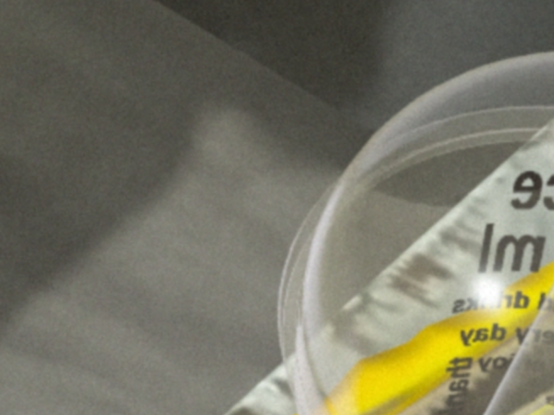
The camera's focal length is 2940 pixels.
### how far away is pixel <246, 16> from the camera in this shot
1.022 m

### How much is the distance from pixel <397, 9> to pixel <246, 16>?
0.071 m

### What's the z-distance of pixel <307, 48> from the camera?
1.010 m

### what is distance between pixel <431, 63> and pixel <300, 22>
0.051 m

